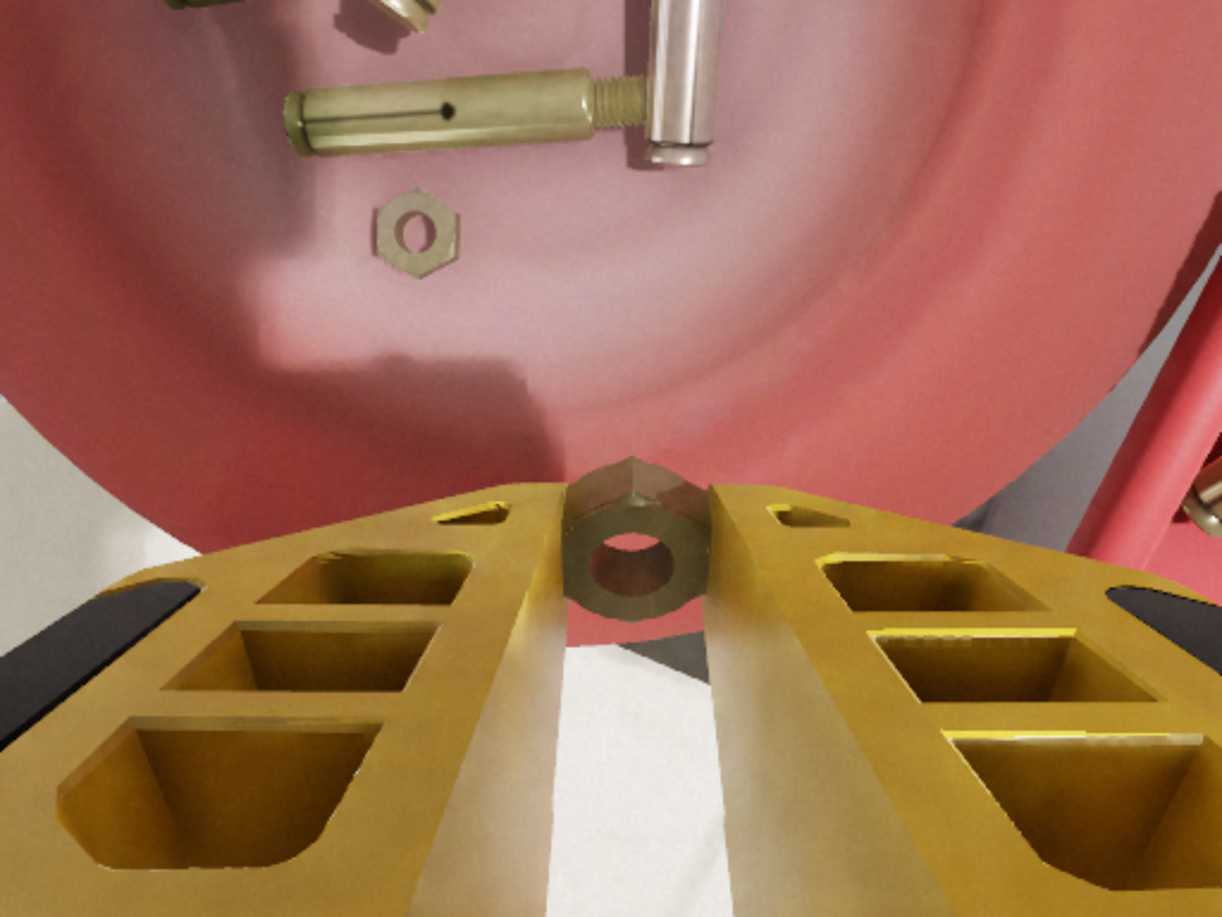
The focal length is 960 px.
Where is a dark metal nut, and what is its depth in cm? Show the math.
Location: (626, 507)
Edges: (561, 539), (710, 539)
Size in pixels = 710 − 561 = 149 px
Real size ≈ 1.3 cm
Depth = focal length × real size ÷ size in pixels = 960 × 1.3 ÷ 149 = 8.4 cm
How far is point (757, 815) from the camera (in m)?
0.064
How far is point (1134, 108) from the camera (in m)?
0.132
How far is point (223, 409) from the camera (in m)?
0.164
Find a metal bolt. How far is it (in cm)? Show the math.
Location: (695, 51)
Edges: (649, 80), (718, 85)
Size in pixels = √((718 − 649)² + (85 − 80)²) = 69 px
Real size ≈ 1.1 cm
Depth = focal length × real size ÷ size in pixels = 960 × 1.1 ÷ 69 = 15.3 cm
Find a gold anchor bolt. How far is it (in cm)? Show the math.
Location: (437, 101)
Edges: (284, 125), (646, 99)
Size in pixels = √((646 − 284)² + (125 − 99)²) = 363 px
Real size ≈ 6.0 cm
Depth = focal length × real size ÷ size in pixels = 960 × 6.0 ÷ 363 = 15.9 cm
